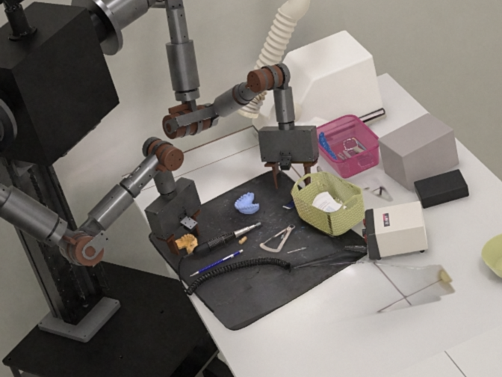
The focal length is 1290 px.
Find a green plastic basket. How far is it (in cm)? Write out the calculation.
Position in the image: (322, 185)
Edges: (316, 227), (340, 178)
Span in pixels = sqrt((340 - 316)^2 + (227 - 178)^2) = 55 px
Actual span: about 14.0 cm
Distance = focal length * actual span / span in pixels = 1290 * 14.0 / 55 = 328.4 cm
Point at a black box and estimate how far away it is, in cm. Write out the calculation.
Position in the image: (428, 188)
Edges: (416, 195), (466, 181)
Span in pixels = sqrt((466 - 416)^2 + (195 - 181)^2) = 52 px
Actual span: about 12.6 cm
Distance = focal length * actual span / span in pixels = 1290 * 12.6 / 52 = 312.6 cm
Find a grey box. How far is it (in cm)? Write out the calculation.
Position in the image: (418, 150)
Edges: (384, 169), (454, 133)
Span in pixels = sqrt((454 - 384)^2 + (169 - 133)^2) = 79 px
Actual span: about 20.6 cm
Distance = focal length * actual span / span in pixels = 1290 * 20.6 / 79 = 336.4 cm
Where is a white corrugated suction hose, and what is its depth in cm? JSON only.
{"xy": [275, 37], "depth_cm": 336.8}
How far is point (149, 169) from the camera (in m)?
3.045
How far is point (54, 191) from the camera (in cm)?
352.8
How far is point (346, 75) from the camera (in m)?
3.453
